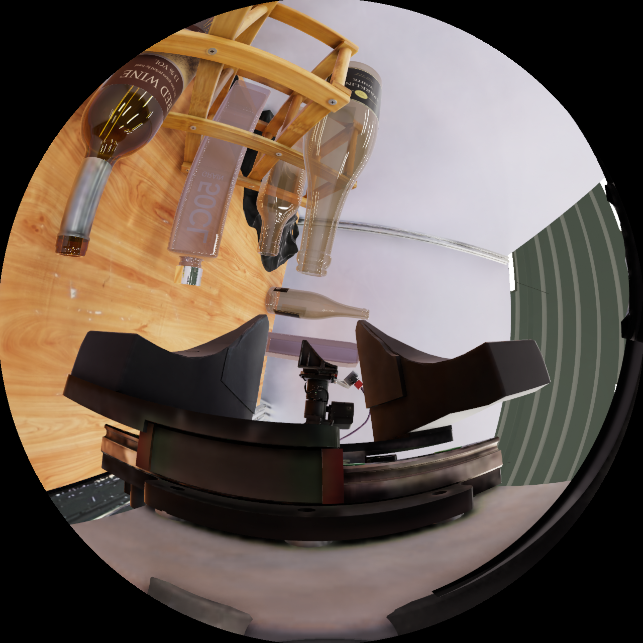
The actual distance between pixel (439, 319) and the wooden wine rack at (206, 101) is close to 85cm.
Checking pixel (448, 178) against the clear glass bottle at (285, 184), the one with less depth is the clear glass bottle at (285, 184).
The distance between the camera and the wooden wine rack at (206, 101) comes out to 11cm.
